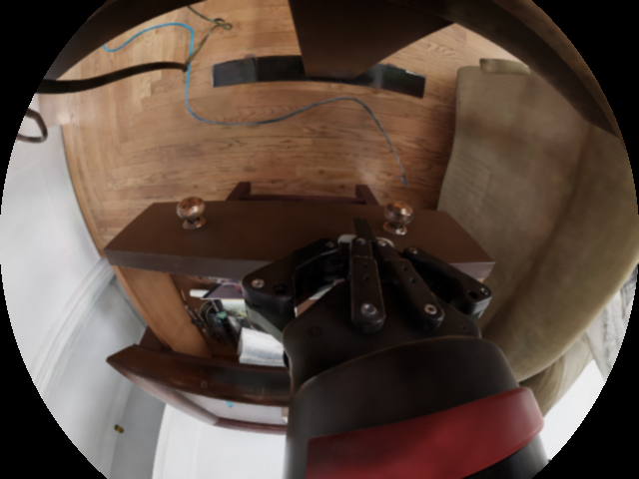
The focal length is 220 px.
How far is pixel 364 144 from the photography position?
69.0cm

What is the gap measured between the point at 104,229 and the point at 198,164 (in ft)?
2.569

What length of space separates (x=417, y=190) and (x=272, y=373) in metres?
0.802

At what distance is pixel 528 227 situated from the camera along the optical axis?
34.1 cm

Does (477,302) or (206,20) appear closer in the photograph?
(477,302)

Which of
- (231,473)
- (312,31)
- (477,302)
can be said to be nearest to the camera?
(477,302)

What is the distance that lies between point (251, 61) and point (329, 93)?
0.882 feet

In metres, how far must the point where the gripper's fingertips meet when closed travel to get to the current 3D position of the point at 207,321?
0.290

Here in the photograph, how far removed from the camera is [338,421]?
1.28 inches

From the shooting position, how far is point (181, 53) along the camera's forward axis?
44.8 cm

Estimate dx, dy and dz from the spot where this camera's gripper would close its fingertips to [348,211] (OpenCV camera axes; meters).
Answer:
(0.000, -0.020, 0.051)

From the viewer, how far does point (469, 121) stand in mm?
501

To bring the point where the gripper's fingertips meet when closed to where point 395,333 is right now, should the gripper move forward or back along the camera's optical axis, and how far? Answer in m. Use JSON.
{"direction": "back", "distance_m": 0.099}

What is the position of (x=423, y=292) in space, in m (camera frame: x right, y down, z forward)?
(0.043, 0.022, 0.082)

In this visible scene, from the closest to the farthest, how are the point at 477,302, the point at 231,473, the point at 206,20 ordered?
the point at 477,302 → the point at 231,473 → the point at 206,20

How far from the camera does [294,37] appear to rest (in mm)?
473

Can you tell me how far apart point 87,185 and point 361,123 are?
52.50 inches

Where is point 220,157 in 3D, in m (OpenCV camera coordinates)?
(-0.350, -0.291, 0.687)

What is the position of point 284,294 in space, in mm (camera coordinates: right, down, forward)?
(-14, 21, 82)

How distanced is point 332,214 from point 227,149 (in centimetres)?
63.7

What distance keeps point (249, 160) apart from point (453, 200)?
2.364 feet

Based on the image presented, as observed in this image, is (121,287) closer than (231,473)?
No

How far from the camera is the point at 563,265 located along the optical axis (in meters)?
0.213

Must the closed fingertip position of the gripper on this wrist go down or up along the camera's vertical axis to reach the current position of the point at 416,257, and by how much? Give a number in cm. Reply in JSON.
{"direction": "down", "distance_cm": 1.9}

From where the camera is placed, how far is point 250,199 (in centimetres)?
63.2

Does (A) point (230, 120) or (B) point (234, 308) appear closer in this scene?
(B) point (234, 308)

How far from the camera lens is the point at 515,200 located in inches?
14.85
